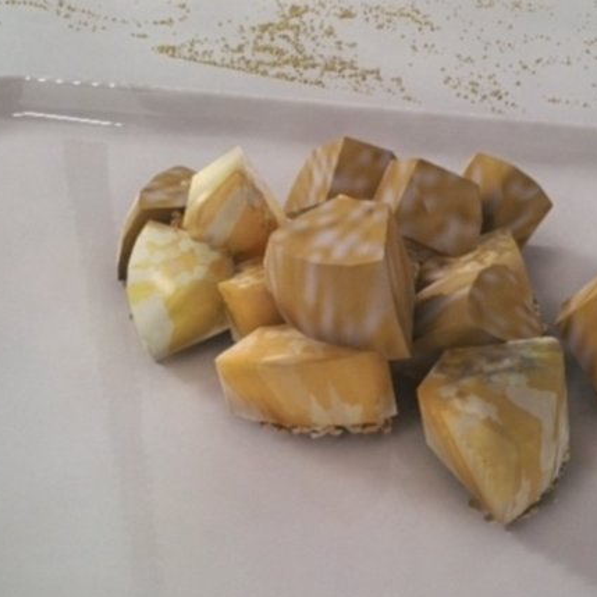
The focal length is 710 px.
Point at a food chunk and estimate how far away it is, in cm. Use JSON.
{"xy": [176, 269], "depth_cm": 14.1}
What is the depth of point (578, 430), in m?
0.126
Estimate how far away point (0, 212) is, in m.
0.179
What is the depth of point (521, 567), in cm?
10.3
